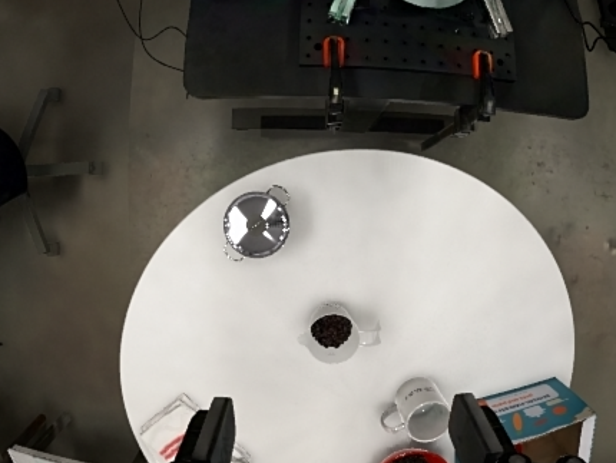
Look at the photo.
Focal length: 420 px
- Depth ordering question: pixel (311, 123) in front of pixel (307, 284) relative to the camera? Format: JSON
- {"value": false}
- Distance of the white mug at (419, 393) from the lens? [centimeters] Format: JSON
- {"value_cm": 64.5}
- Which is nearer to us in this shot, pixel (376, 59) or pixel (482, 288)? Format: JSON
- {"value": "pixel (376, 59)"}
